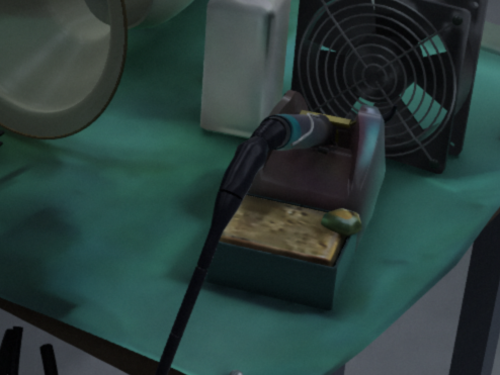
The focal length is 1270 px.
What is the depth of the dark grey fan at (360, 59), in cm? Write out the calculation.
True size ≈ 12.9 cm
Opposite edges: (295, 43), (473, 87)
Size in pixels = √((473 - 295)² + (87 - 43)²) = 183 px
Depth = focal length · true size / size in pixels = 1270 · 12.9 / 183 = 89.5 cm
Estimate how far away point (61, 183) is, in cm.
85.5
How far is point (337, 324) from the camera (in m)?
0.73
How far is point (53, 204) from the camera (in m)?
0.83
